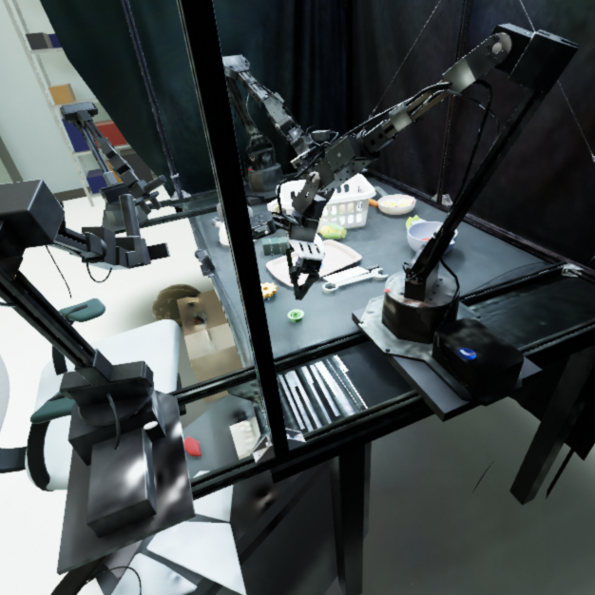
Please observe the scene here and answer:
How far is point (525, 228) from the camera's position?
0.932m

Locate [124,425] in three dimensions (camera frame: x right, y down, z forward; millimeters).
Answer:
(-236, 174, 504)

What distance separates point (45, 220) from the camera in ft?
1.085

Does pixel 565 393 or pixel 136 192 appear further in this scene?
pixel 136 192

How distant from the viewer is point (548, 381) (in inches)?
40.11

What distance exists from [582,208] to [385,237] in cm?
44.5

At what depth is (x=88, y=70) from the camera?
1.225 metres

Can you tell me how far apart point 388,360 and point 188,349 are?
41.31 inches

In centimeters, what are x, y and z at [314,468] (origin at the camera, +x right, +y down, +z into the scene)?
(3.1, 32.1, 69.7)

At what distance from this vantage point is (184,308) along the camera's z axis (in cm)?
177.6

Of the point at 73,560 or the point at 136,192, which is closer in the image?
the point at 73,560

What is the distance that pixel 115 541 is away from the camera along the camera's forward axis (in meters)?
0.433

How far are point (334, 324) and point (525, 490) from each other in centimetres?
88.0

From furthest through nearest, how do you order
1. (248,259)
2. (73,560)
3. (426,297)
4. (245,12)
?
1. (245,12)
2. (426,297)
3. (73,560)
4. (248,259)

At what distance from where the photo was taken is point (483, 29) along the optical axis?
885 millimetres

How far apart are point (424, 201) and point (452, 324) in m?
0.747

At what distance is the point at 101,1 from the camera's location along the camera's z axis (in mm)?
1116
